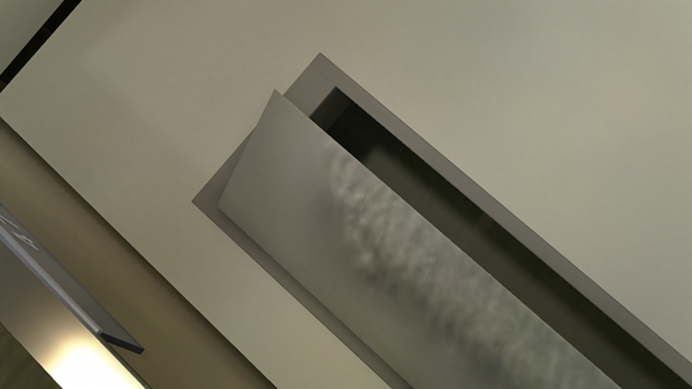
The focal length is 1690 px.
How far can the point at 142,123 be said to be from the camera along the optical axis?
1173mm

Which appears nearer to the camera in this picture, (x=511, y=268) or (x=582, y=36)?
(x=582, y=36)

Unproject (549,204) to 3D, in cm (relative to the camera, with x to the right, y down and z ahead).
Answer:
(12.7, 0.7, 105.8)

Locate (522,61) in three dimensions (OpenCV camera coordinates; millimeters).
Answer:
(114, -85, 1089)

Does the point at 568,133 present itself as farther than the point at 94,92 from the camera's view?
No

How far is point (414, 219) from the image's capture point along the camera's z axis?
1.032 m

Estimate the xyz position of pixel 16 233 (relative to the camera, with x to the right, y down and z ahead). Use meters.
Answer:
(-0.175, 0.021, 0.900)

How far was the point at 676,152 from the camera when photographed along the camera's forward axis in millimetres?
1040

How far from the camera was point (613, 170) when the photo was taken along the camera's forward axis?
3.446 ft

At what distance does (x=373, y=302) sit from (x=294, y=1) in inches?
8.98

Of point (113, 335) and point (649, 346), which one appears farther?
point (649, 346)

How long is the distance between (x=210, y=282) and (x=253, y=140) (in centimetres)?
10.1

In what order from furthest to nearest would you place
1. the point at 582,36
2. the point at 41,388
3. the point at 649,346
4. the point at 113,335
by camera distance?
the point at 41,388 → the point at 582,36 → the point at 649,346 → the point at 113,335

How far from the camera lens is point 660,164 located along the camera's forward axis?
1.041m

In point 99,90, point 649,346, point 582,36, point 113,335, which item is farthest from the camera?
point 99,90

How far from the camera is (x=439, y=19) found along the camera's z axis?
1117 millimetres

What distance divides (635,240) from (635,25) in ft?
0.459

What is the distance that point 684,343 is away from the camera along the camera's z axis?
1.008 m

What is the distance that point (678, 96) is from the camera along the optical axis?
1.049 meters

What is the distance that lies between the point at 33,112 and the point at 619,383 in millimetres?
459

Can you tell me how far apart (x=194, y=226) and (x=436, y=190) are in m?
0.230

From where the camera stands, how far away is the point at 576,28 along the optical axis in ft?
3.553

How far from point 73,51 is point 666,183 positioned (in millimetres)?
437
